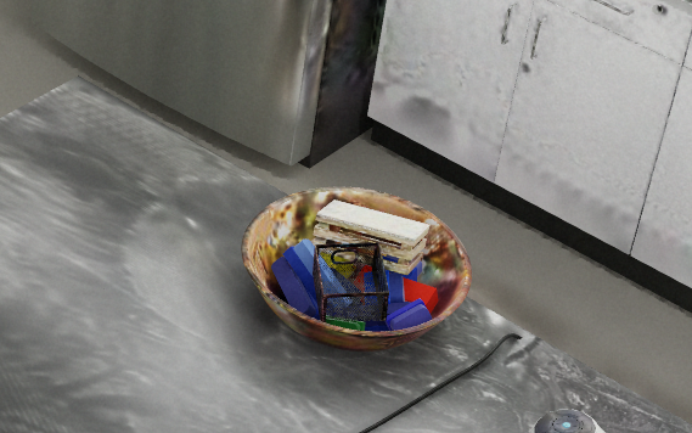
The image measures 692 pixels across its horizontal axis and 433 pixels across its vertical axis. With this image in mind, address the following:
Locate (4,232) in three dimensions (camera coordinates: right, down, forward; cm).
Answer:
(-53.1, 2.5, 304.6)

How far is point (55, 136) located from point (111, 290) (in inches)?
15.96

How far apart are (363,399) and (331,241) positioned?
347 mm

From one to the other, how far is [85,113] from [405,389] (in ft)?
2.700

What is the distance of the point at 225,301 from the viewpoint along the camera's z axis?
2.984m

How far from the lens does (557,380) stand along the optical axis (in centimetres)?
294.0

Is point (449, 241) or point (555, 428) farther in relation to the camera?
point (449, 241)

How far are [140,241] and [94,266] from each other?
9.9 cm

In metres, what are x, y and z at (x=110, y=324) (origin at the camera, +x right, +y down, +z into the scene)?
(-0.351, 0.160, 2.907)

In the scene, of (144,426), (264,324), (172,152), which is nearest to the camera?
(144,426)

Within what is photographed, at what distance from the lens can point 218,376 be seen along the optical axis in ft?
9.336

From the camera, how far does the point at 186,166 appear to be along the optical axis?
324.9 cm

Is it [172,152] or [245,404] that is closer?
[245,404]

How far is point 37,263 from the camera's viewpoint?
299.7 centimetres

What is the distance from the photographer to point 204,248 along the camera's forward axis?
3080 mm

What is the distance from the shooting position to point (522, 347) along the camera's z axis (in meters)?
2.991

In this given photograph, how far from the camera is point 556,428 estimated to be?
226.8cm
